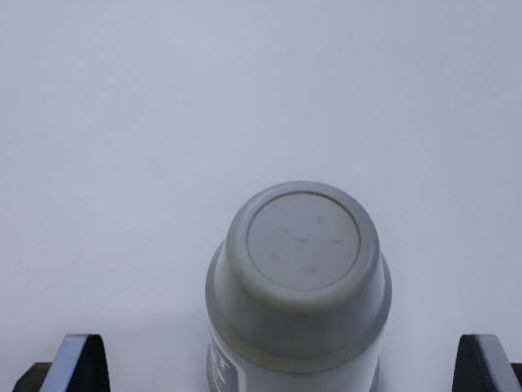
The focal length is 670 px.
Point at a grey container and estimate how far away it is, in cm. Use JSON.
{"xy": [325, 274], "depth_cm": 12.0}
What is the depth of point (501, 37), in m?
0.250
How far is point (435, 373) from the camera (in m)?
0.183
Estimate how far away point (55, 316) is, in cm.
18.9
